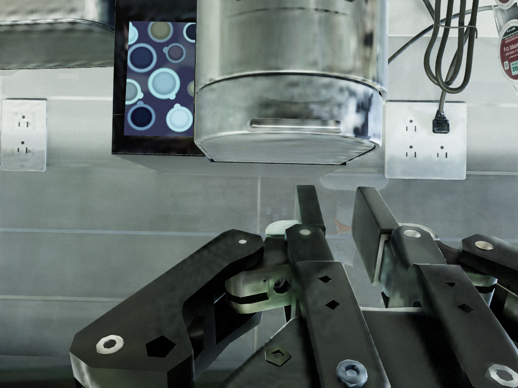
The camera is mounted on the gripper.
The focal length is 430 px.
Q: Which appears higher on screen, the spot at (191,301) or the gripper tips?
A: The gripper tips
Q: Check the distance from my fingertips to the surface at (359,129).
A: 8.4 centimetres
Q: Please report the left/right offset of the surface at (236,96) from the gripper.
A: Left: 4.3 centimetres
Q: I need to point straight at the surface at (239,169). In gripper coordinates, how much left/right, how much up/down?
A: Left: 5.3 centimetres, down: 8.7 centimetres
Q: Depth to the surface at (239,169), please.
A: 46.3 centimetres
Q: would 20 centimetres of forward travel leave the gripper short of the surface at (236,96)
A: No
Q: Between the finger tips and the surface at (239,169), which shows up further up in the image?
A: The surface at (239,169)
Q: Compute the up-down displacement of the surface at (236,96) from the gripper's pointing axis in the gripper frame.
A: Up: 2.9 centimetres
